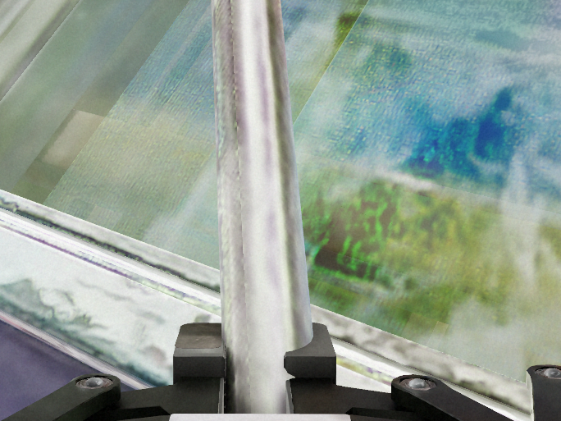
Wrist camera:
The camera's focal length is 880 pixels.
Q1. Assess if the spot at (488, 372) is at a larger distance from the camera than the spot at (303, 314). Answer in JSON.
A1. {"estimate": true}

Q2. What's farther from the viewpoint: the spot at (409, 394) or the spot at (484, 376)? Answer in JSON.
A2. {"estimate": "spot at (484, 376)"}

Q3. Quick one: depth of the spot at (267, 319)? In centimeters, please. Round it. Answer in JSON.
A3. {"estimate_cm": 14}

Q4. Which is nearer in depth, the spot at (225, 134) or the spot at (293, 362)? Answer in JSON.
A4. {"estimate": "spot at (293, 362)"}

